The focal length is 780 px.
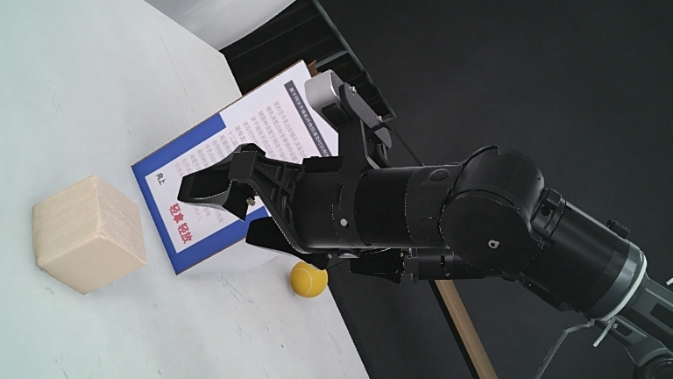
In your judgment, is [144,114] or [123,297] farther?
[144,114]

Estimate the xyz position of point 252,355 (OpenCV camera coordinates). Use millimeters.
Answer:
(-97, 193, 903)

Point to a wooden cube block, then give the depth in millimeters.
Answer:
[103,233], 563 millimeters

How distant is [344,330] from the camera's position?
138.4cm

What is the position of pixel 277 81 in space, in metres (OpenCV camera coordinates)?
(-0.060, -0.110, 0.791)

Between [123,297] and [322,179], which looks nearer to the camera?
[322,179]

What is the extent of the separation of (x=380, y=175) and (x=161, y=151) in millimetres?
345

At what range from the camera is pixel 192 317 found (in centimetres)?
79.3

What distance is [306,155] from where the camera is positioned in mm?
781

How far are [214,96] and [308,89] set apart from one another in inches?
28.53

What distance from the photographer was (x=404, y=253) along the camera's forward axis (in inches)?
46.09

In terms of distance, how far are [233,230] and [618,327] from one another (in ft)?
1.892

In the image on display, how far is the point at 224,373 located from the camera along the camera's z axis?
31.71 inches

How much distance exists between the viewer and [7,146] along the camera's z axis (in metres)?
0.610

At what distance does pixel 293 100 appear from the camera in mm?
786

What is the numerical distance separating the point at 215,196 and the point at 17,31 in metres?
0.298

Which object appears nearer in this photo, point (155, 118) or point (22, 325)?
point (22, 325)

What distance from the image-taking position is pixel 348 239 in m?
0.553
